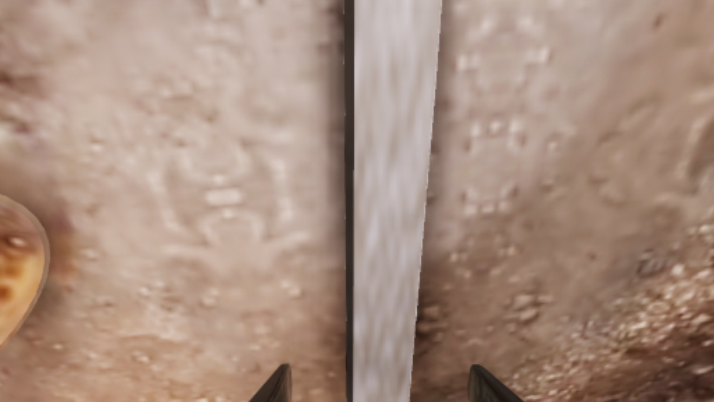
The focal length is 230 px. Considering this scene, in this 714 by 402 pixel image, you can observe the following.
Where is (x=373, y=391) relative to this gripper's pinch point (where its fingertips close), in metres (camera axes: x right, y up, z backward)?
(-0.002, -0.006, -0.003)

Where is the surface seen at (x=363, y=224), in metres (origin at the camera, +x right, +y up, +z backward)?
(0.002, -0.007, -0.070)

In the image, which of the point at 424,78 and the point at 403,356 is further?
the point at 403,356

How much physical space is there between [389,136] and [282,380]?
0.275 feet

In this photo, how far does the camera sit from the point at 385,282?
0.075m

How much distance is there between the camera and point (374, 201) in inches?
2.67

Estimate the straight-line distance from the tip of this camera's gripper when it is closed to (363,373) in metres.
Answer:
0.006

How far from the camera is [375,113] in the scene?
6.2cm

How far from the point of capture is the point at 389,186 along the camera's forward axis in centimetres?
6.7

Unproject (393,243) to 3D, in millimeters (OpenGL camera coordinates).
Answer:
(12, -13, -72)

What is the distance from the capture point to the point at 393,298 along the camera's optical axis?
3.01 inches

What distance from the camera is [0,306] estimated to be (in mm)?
67

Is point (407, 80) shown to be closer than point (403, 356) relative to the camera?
Yes

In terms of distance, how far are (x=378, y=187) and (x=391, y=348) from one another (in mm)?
58

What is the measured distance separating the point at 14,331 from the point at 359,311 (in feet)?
0.328

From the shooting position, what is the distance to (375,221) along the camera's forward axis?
6.9 cm

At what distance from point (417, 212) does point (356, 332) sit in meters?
0.047

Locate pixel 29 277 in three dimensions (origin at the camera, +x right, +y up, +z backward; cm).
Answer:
(-10.0, -2.3, -7.0)

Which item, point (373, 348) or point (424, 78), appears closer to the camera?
point (424, 78)

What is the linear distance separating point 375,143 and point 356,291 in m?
0.047

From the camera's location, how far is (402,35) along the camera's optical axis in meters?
0.057

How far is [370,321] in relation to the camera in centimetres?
7.9
